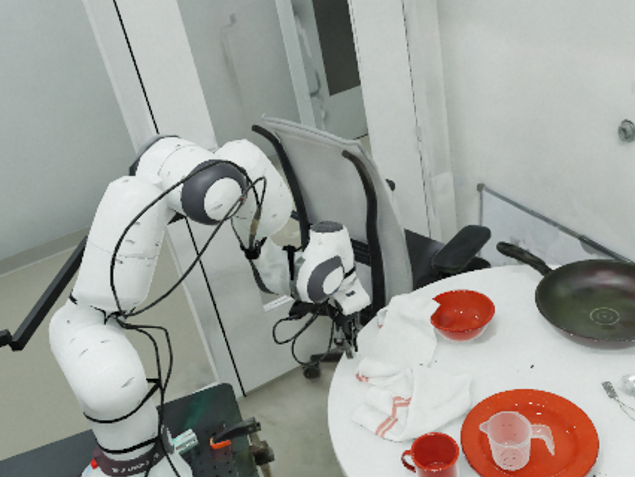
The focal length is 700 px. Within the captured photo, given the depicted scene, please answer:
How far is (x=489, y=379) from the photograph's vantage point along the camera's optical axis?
60.50 inches

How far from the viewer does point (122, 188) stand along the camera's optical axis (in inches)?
41.17

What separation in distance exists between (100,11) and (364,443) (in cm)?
136.1

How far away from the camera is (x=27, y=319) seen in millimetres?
1443

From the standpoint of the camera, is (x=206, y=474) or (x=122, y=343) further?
(x=206, y=474)

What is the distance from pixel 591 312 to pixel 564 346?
138 millimetres

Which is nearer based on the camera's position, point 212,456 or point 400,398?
point 212,456

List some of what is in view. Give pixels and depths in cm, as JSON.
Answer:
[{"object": "black frying pan", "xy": [613, 315], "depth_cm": 163.5}, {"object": "clear plastic measuring cup", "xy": [517, 433], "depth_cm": 133.5}, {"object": "red mug", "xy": [433, 462], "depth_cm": 136.5}, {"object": "red bowl", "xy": [458, 307], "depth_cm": 173.8}]

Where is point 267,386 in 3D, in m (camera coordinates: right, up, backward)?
(-0.198, -0.589, -2.752)

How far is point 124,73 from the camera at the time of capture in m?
2.040

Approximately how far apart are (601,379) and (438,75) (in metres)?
1.416

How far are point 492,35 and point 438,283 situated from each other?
0.883 meters

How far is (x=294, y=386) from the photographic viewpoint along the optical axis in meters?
2.723

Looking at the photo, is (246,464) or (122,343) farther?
(246,464)

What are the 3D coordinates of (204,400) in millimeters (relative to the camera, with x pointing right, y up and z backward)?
(-252, -362, -1554)

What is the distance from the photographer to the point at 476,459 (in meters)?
1.321

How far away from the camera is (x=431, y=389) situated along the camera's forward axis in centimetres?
149.3

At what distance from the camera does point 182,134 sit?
2191mm
